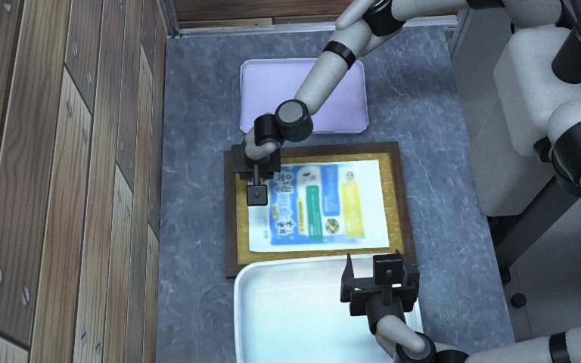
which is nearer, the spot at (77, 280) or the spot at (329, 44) The spot at (77, 280) sits closer.
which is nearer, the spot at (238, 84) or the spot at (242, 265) The spot at (242, 265) sits closer.
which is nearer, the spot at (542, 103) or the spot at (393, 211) The spot at (542, 103) sits closer.
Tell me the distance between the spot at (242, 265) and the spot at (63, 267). They're about 58.5 cm apart.
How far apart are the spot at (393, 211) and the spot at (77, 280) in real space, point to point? About 75.4 cm, straight-line.
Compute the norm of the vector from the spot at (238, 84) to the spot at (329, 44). It comes to 39.1 cm.
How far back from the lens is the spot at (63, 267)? 71.6 cm from the camera.
